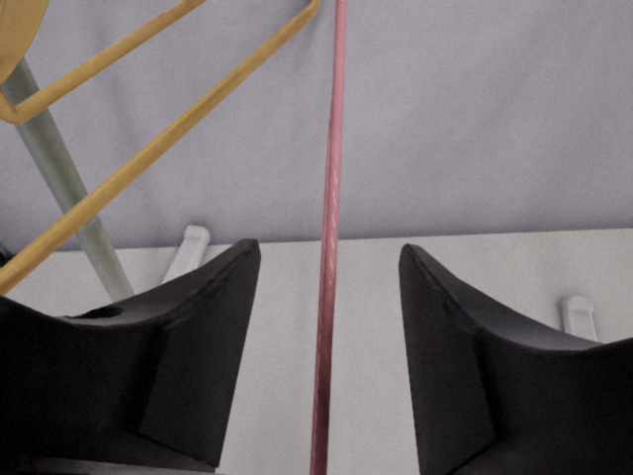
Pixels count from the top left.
For the yellow hanger seen at x=33, y=260 and the pink hanger seen at x=336, y=148, which is farther from the camera? -> I'd go with the yellow hanger.
Distance of the point at x=368, y=174 from the lens? Use centimetres. -> Looks like 58.0 cm.
Find the distance between the point at x=475, y=463 and the pink hanger seen at x=336, y=148. Use centimetres. -> It comes to 10.6 cm.
